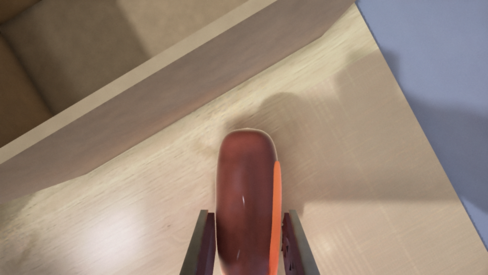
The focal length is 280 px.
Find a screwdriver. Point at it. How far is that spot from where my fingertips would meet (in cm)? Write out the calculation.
Where the fingertips would meet: pixel (248, 230), depth ≈ 13.3 cm
Screwdriver: pixel (253, 154), depth ≈ 11.5 cm
Ahead = object depth − fingertip depth = 11.5 − 13.3 = -1.8 cm
Right of the fingertips ≈ 0.2 cm
Down from the fingertips ≈ -3.7 cm
Total distance = √(ahead² + right² + down²) = √((-1.8)² + 0.2² + (-3.7)²) = 4.1 cm
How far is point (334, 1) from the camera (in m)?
0.09
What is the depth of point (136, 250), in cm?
16.9
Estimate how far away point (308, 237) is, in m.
0.17
